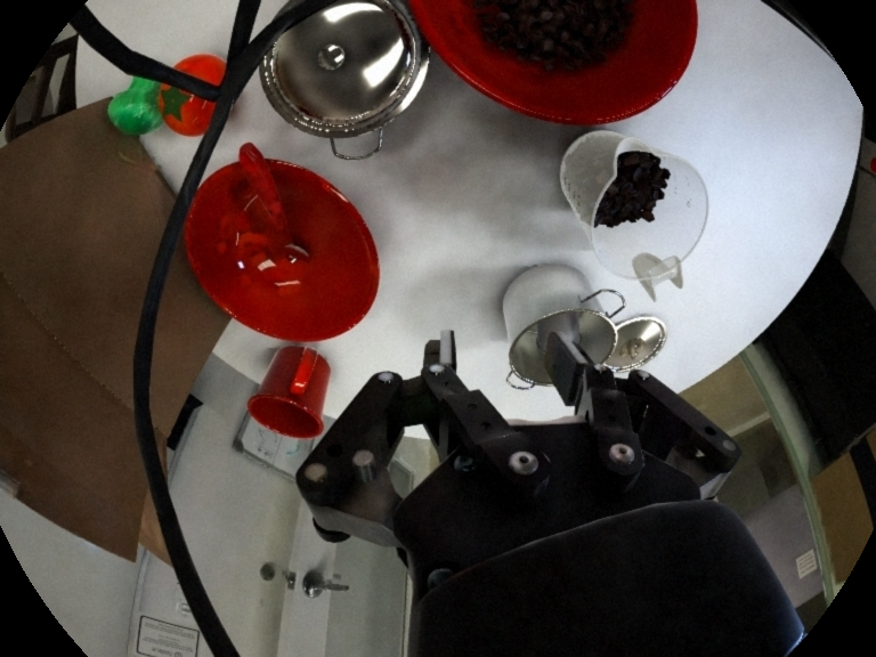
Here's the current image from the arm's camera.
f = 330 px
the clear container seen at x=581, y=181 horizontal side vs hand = Right.
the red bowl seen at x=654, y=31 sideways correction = Right by 9.9 cm.
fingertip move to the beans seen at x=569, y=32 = Right by 5.0 cm, up by 19.2 cm, forward by 4.8 cm.
